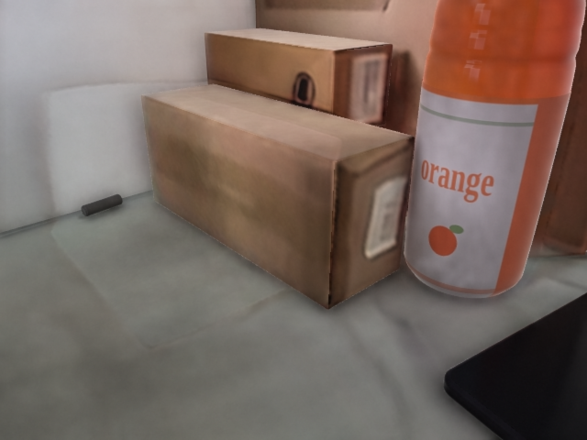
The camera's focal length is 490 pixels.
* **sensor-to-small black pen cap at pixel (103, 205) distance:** 0.491 meters
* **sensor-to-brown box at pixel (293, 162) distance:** 0.329 meters
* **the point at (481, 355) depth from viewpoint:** 0.295 meters
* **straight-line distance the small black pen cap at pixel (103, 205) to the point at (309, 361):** 0.291 meters
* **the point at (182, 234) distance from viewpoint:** 0.455 meters
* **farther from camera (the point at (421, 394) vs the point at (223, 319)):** the point at (223, 319)
